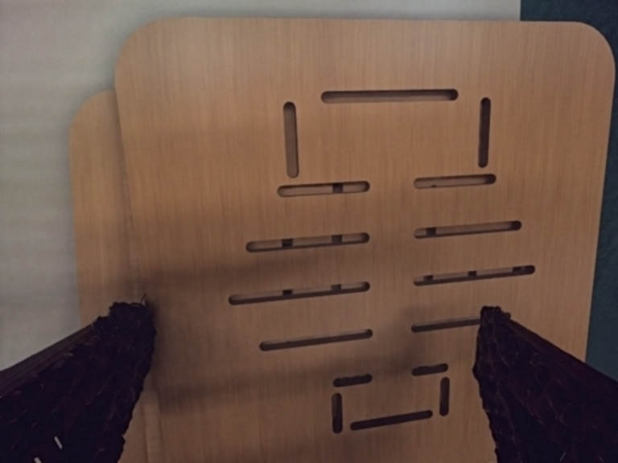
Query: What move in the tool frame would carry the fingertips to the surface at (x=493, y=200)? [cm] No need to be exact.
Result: right by 5cm, then up by 2cm, then forward by 3cm
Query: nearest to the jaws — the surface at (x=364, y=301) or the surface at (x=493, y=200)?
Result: the surface at (x=364, y=301)
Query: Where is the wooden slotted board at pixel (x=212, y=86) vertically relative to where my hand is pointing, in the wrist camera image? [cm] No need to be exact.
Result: up by 6cm
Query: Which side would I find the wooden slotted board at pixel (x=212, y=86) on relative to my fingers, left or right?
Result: left
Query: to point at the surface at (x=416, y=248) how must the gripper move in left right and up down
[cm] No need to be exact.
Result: right by 3cm, then up by 1cm
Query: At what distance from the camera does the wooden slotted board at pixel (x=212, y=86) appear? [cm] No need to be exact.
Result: 10cm
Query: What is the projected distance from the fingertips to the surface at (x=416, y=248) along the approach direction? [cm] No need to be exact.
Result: 2cm
